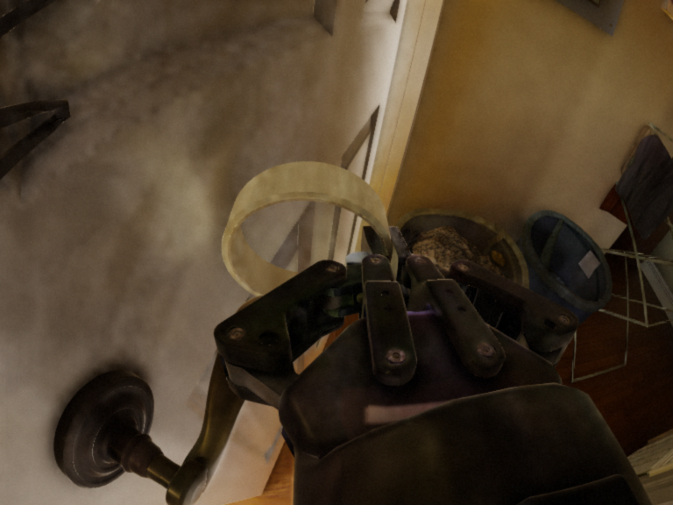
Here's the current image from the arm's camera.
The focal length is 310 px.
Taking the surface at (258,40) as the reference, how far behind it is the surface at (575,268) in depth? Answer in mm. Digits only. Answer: 893
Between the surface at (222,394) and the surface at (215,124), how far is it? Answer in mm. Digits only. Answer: 120
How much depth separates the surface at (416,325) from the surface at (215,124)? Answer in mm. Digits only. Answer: 37
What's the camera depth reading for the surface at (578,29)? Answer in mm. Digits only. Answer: 531
